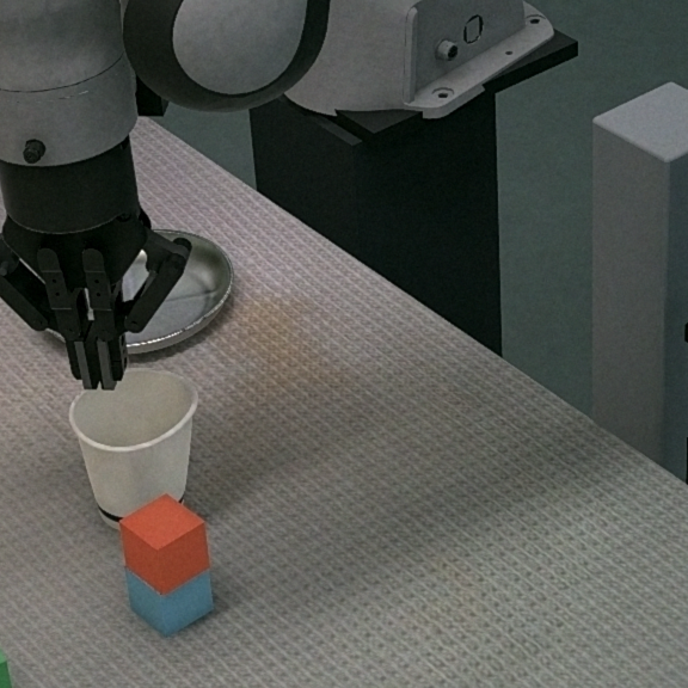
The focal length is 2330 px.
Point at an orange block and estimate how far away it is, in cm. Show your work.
Pixel: (173, 553)
Edge pixels: (142, 506), (187, 581)
Apparent span = √((187 - 142)² + (581 - 506)²) = 87 px
Physical span ≈ 5.0 cm
Depth = focal length × physical span / apparent span = 2330 × 5.0 / 87 = 133.9 cm
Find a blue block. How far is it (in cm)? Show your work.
Pixel: (177, 608)
Edge pixels: (130, 601), (212, 603)
Apparent span = √((212 - 130)² + (603 - 601)²) = 82 px
Physical span ≈ 4.8 cm
Depth = focal length × physical span / apparent span = 2330 × 4.8 / 82 = 136.4 cm
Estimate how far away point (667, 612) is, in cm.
131.6
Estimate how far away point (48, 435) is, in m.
1.500
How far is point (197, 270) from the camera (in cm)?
163.3
